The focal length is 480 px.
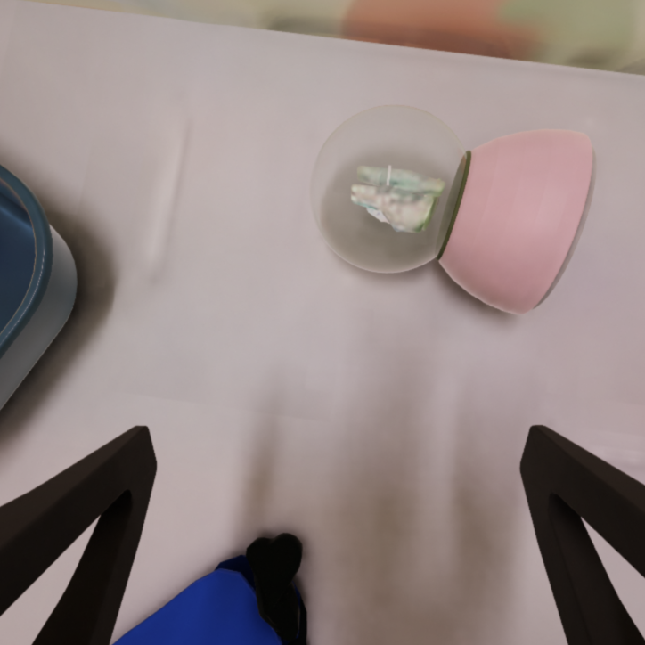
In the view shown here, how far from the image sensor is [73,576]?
9.6cm

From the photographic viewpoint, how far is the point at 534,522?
106mm

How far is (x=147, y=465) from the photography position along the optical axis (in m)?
0.11

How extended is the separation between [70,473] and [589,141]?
213 mm

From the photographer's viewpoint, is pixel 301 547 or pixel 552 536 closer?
pixel 552 536

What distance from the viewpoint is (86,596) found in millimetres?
93

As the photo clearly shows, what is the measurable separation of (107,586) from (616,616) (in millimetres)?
97

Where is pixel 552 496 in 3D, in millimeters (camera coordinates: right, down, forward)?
(48, 36, 100)

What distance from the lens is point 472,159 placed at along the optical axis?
0.21m

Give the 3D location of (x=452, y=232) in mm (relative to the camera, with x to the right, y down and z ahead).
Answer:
(56, -39, 209)

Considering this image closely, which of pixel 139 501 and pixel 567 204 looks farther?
pixel 567 204

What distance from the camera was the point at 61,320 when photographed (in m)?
0.25

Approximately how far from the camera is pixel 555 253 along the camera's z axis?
0.618 ft

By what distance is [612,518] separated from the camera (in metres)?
0.08

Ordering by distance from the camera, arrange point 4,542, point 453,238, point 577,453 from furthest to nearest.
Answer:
point 453,238 > point 577,453 > point 4,542

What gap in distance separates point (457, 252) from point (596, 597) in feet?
0.48

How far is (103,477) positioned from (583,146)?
0.20m
